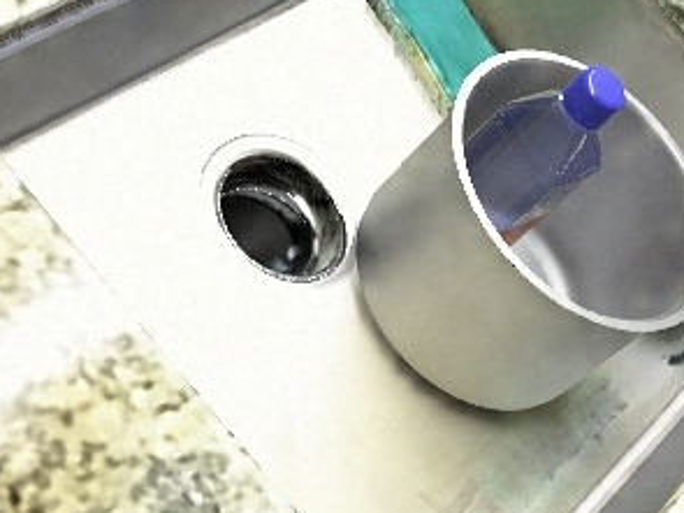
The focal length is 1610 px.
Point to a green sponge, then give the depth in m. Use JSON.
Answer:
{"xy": [439, 59], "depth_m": 1.129}

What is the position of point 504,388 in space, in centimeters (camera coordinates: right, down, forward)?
(9.9, 8.1, 97.9)

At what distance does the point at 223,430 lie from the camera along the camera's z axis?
0.719 m

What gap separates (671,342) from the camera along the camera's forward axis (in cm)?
113.8

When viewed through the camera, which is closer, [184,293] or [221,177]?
[184,293]

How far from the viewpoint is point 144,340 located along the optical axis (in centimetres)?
72.3

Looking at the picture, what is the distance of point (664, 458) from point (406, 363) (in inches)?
6.90

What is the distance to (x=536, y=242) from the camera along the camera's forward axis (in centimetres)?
110.8

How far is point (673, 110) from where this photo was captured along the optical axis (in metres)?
1.132

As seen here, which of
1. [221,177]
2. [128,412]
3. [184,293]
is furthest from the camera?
[221,177]

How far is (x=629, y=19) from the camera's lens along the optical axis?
1125 millimetres

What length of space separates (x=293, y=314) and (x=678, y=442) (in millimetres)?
263

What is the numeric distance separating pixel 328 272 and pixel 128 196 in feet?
0.442

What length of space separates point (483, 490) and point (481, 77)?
25.1 cm

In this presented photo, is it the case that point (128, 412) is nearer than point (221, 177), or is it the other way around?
point (128, 412)

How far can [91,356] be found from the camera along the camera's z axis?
70.5 cm

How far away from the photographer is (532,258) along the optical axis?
3.615ft

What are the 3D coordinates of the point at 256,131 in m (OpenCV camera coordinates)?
(-0.055, -0.080, 1.046)
